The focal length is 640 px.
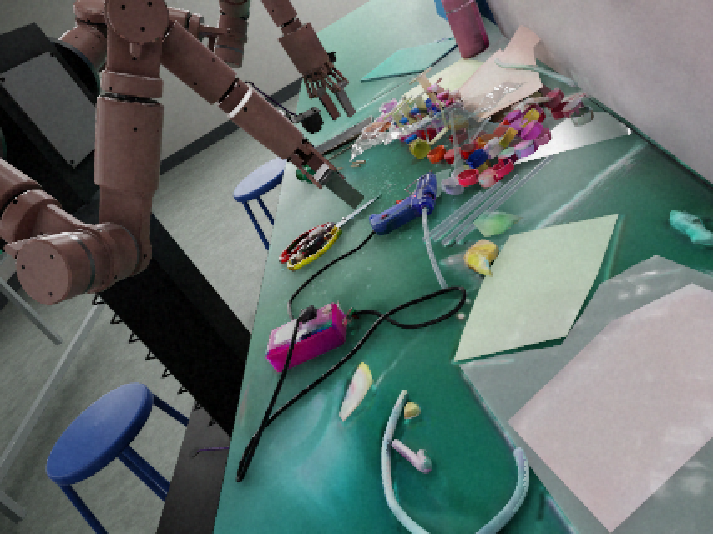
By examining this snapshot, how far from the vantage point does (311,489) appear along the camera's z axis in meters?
0.616

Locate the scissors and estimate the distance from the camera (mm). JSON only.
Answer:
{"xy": [308, 247], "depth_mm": 1050}

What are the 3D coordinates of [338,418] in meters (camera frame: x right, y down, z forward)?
(-0.019, 0.160, 0.682)

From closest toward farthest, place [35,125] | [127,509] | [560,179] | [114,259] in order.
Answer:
[114,259], [560,179], [35,125], [127,509]

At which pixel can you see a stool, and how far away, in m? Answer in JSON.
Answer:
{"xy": [96, 439], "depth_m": 1.619}

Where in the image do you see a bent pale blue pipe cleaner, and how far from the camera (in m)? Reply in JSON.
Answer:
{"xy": [409, 523], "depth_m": 0.508}

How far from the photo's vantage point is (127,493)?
2241mm

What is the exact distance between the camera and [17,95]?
1037mm

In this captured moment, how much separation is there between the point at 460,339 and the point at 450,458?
153mm

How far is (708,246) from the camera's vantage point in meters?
0.587

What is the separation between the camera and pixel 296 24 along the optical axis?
1.253 metres

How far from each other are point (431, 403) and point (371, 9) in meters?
2.584

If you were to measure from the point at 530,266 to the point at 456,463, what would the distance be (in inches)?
10.16

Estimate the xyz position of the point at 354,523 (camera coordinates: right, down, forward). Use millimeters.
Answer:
(-1, 221, 554)

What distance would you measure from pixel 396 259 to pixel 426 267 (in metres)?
0.072

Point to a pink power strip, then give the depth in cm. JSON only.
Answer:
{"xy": [319, 339], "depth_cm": 77.8}

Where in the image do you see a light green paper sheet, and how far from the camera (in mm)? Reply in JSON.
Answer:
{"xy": [538, 311], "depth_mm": 639}

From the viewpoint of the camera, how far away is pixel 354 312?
32.00 inches

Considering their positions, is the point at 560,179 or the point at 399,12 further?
the point at 399,12

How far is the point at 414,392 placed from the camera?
0.647 meters

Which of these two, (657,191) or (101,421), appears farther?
(101,421)

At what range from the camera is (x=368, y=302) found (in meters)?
0.838

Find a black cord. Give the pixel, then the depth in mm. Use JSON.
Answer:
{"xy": [252, 444], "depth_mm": 689}
